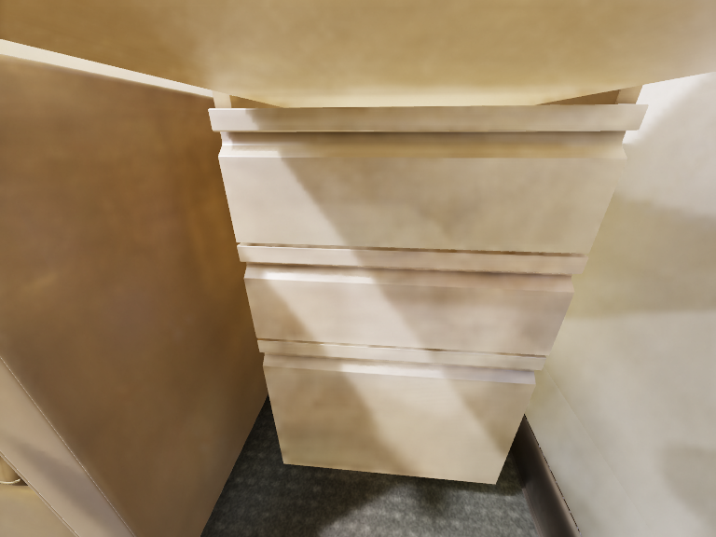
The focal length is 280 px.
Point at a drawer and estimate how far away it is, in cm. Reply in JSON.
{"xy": [364, 171], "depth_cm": 27.3}
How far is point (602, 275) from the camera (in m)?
0.39
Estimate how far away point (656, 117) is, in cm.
31.9
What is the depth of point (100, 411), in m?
0.28
